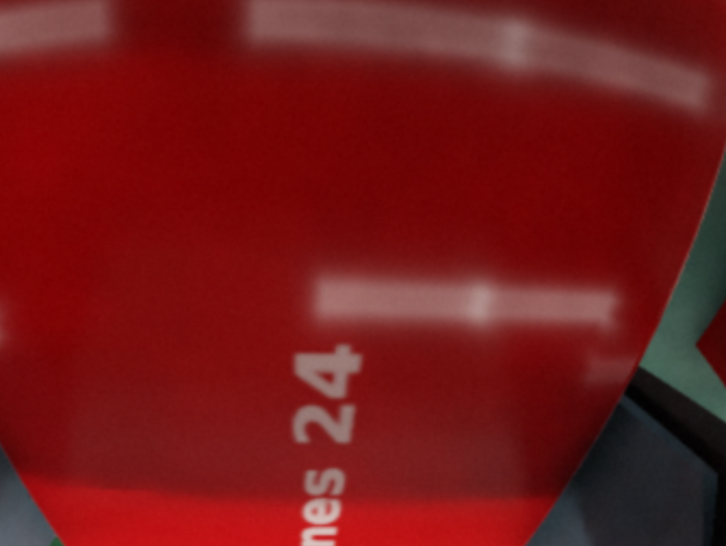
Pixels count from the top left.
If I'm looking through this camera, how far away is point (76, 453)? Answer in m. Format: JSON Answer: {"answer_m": 0.042}
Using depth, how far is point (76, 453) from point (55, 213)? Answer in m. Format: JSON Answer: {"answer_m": 0.027}
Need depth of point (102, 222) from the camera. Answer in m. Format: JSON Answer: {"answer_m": 0.030}
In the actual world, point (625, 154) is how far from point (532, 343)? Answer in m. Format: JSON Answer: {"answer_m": 0.016}
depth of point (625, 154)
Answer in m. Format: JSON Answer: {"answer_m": 0.031}
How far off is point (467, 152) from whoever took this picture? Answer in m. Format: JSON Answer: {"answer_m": 0.030}
